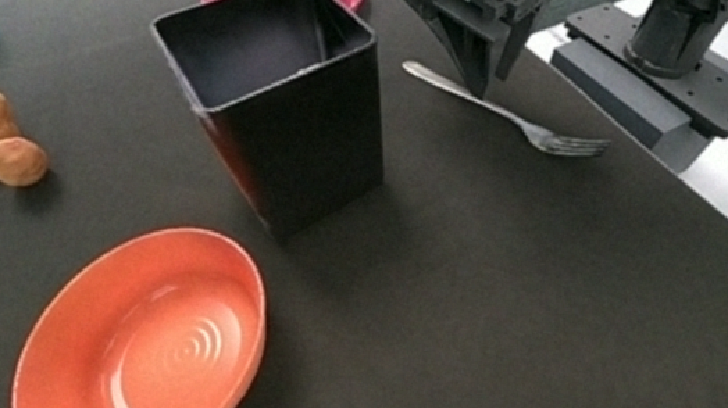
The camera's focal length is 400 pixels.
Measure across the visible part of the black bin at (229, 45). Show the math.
True size ≈ 9.7 cm
Opposite edges: (208, 136), (377, 41)
Apparent size = √((377 − 208)² + (136 − 41)²) = 194 px
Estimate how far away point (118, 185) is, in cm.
31.6
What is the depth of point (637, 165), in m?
0.318
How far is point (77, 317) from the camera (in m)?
0.219
